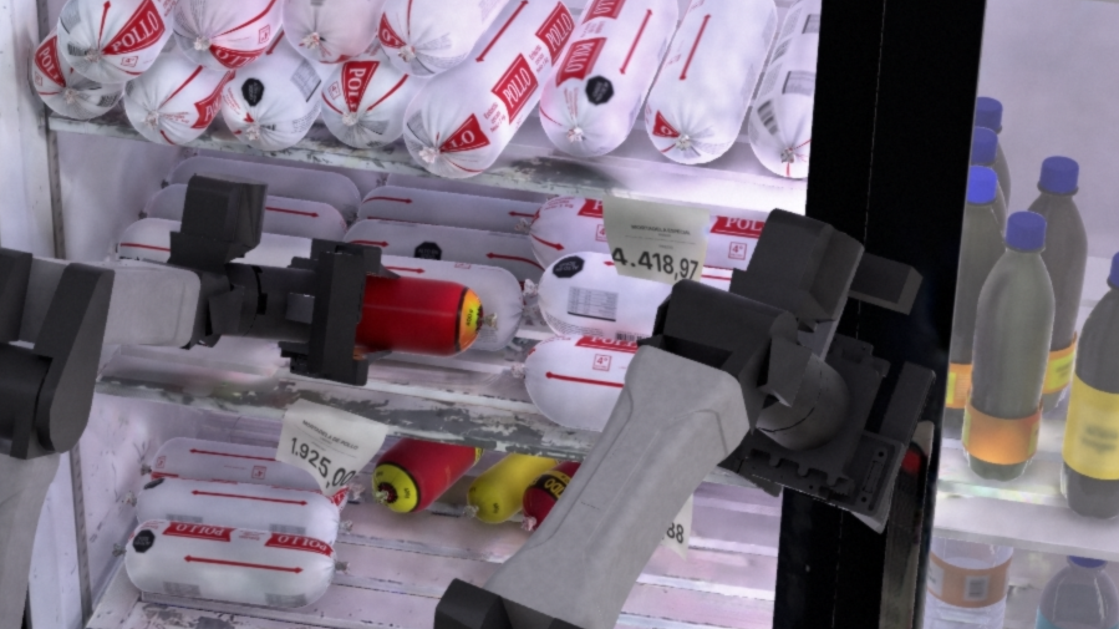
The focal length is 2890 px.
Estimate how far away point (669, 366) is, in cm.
161.0
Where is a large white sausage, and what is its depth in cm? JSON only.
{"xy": [611, 42], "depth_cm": 222.7}
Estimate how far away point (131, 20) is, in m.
2.119
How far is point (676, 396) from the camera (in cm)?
159.6
